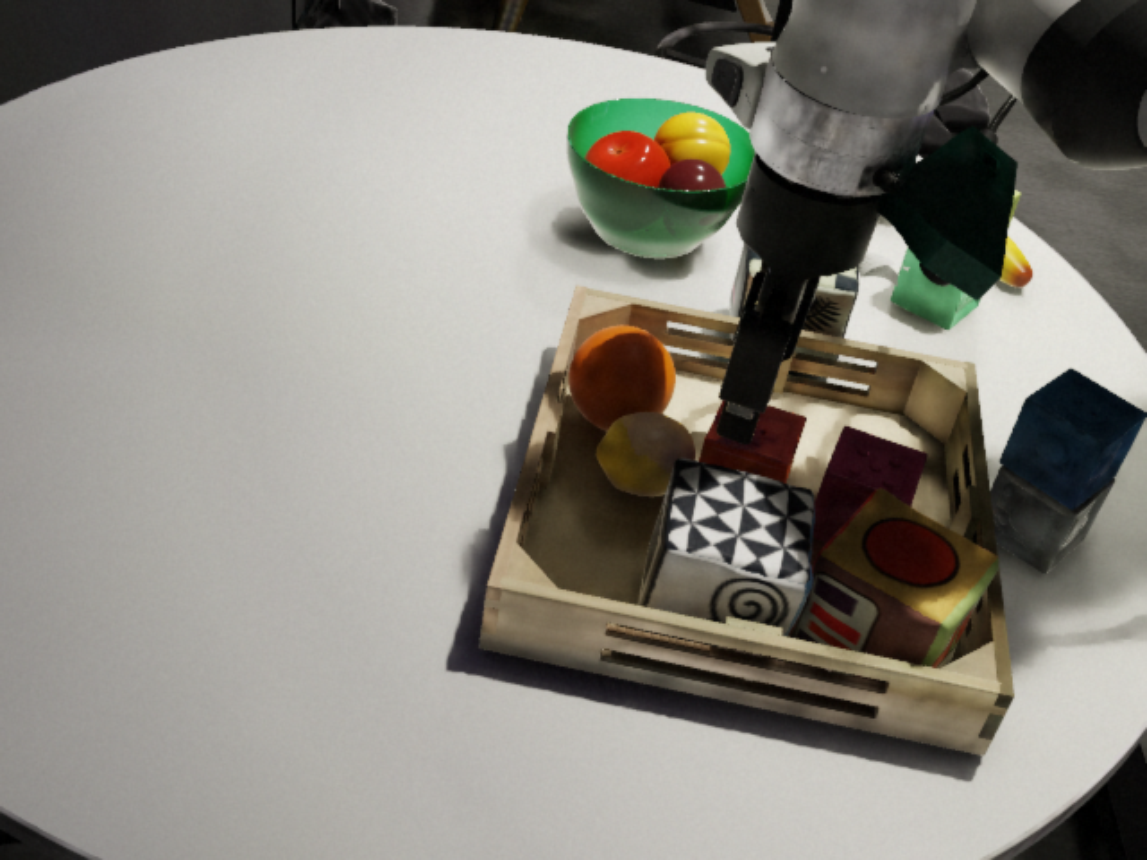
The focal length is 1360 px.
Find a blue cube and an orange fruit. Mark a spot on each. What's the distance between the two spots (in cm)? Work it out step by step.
Blue cube: pixel (1078, 420), depth ≈ 81.8 cm
Orange fruit: pixel (624, 359), depth ≈ 86.3 cm
Gap in the image plane ≈ 27.3 cm
Depth gap = 86.3 − 81.8 = 4.5 cm
Total distance = √(gap in the image plane² + depth gap²) = √(27.3² + 4.5²) = 27.7 cm
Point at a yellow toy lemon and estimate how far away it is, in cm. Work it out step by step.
Pixel: (629, 455)
Opposite edges: (614, 485), (673, 419)
Span in pixels = √((673 − 614)² + (485 − 419)²) = 89 px
Actual span ≈ 5.5 cm
Depth = focal length × actual span ÷ span in pixels = 1360 × 5.5 ÷ 89 = 84.0 cm
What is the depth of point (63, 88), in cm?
117.8
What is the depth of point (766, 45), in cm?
75.6
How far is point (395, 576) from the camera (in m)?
0.790
